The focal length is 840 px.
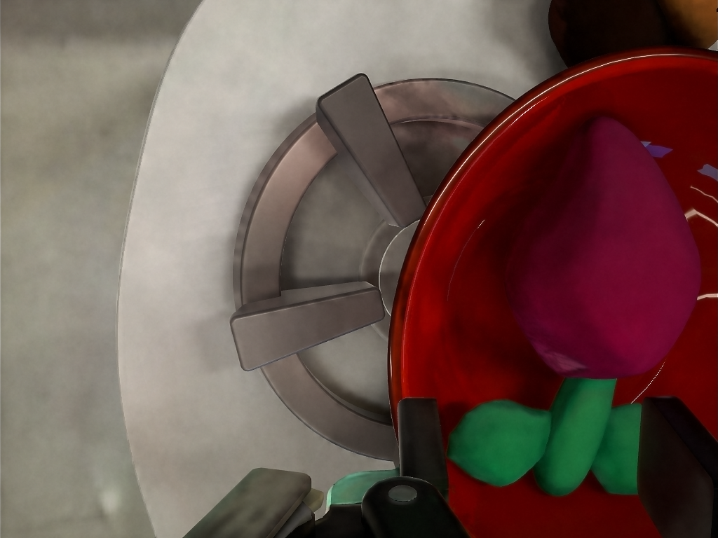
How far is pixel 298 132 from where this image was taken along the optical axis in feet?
0.87

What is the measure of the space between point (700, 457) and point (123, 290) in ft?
0.60

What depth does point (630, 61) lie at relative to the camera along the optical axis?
0.709 ft

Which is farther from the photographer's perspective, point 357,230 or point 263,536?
point 357,230

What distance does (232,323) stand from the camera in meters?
0.25

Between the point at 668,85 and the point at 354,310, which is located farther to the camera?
the point at 354,310

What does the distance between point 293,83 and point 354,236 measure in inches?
2.07

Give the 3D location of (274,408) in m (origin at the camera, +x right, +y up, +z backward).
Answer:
(-0.028, -0.047, -0.283)

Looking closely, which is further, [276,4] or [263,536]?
[276,4]

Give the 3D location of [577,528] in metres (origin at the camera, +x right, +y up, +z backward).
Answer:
(0.068, -0.081, -0.262)

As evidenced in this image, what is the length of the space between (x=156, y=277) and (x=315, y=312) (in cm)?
5.2

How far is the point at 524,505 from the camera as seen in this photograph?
26.1 centimetres

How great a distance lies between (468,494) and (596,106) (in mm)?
118

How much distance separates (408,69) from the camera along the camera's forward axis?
0.920ft

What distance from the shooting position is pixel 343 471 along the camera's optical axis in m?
0.29

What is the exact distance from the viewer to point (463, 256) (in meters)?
0.27

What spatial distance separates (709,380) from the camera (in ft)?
0.94

